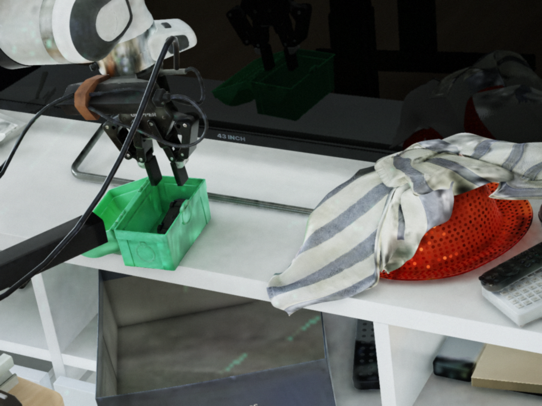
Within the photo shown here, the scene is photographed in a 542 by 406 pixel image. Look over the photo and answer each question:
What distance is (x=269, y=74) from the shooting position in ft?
7.00

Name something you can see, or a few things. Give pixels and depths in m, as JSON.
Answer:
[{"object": "striped cloth", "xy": [362, 223], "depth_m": 1.956}]

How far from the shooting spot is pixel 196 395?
1.99 metres

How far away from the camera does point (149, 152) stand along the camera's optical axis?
206.2cm

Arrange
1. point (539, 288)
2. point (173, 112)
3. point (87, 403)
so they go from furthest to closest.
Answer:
point (87, 403)
point (173, 112)
point (539, 288)

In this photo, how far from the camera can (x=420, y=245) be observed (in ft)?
6.35

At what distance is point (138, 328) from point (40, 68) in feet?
1.38

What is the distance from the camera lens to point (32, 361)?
8.804 ft

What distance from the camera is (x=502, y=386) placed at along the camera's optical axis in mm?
2040

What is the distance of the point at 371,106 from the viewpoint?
2.09 m

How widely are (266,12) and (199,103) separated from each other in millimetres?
222

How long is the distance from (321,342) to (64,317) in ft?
1.25

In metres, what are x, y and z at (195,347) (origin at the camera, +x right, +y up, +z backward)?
(-0.108, -0.207, -2.202)

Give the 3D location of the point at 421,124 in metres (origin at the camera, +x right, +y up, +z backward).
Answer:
(0.203, 0.105, -2.065)

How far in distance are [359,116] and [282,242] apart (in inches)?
8.24

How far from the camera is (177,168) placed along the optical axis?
80.45 inches

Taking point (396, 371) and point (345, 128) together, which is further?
point (345, 128)

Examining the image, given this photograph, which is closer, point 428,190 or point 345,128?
point 428,190
